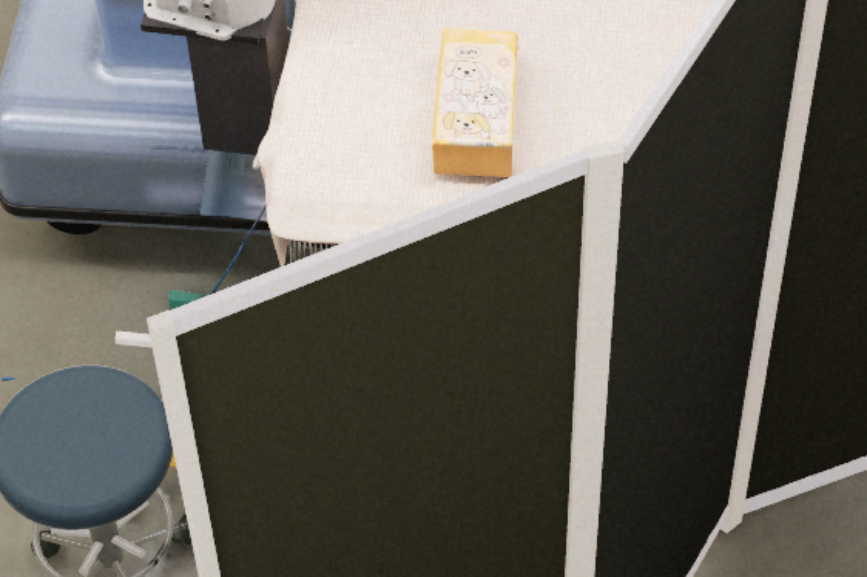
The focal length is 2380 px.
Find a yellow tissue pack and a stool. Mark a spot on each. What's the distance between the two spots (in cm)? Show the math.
Yellow tissue pack: at (463, 64), depth ≈ 392.1 cm
Stool: at (60, 443), depth ≈ 385.3 cm
Offset in the image plane ≈ 89.6 cm
Depth offset = 392.1 - 385.3 = 6.8 cm
Distance = √(offset in the image plane² + depth offset²) = √(89.6² + 6.8²) = 89.9 cm
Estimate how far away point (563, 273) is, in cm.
279.0
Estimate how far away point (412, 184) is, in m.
3.878
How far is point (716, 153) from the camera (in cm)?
306.5
